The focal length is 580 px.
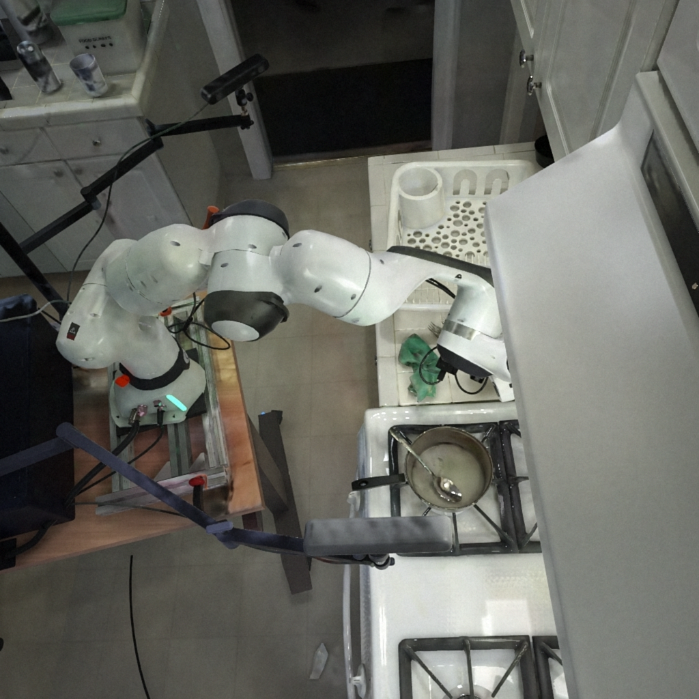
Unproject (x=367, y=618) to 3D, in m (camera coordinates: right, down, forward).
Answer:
(0.034, 0.505, 1.089)

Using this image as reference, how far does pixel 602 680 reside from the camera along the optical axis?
41.7 cm

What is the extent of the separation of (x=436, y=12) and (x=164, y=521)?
219.5 cm

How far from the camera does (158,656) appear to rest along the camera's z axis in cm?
189.7

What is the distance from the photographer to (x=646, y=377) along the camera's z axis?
19.72 inches

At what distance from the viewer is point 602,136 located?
0.64m

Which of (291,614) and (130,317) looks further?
(291,614)

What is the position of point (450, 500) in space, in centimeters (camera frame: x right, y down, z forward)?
(19.3, 28.7, 110.4)

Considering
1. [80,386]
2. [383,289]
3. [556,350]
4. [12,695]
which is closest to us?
[556,350]

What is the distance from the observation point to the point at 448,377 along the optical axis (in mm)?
1279

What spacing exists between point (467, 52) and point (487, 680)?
231.8 centimetres

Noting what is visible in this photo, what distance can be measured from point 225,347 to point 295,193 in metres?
1.68

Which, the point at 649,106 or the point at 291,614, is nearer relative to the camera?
the point at 649,106

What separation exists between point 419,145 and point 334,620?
224.7 cm

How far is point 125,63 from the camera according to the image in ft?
6.41

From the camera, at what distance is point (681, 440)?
0.47 meters

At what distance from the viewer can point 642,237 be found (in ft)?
1.85
